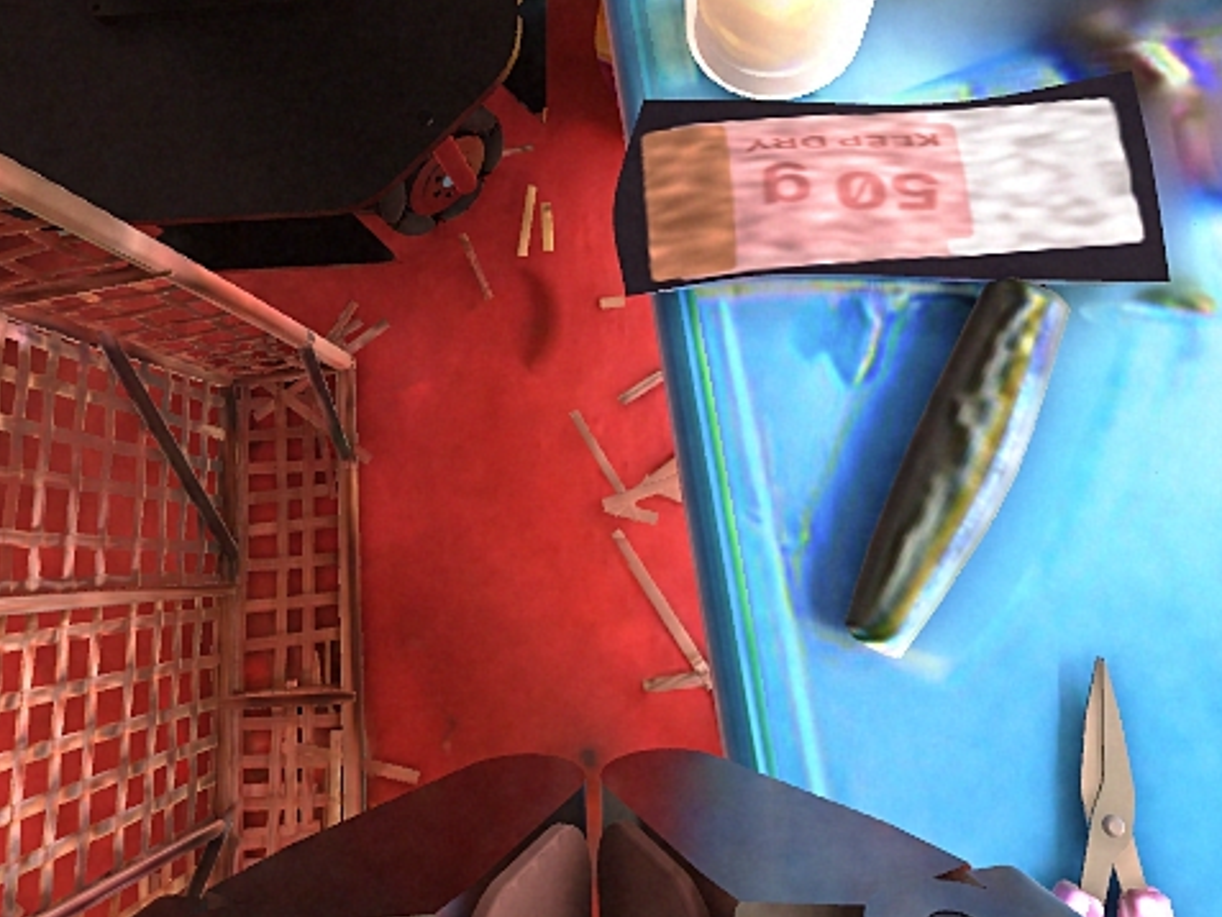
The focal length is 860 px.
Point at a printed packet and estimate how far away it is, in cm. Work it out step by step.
Location: (787, 198)
Endpoints: (612, 210), (1155, 176)
Size in pixels = sqrt((1155 - 612)^2 + (210 - 176)^2) = 544 px
Actual size ≈ 21.0 cm
Distance = focal length * actual size / size in pixels = 860 * 21.0 / 544 = 33.2 cm
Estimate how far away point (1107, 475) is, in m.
0.327
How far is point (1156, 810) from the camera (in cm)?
30.0
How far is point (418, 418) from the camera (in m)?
0.862
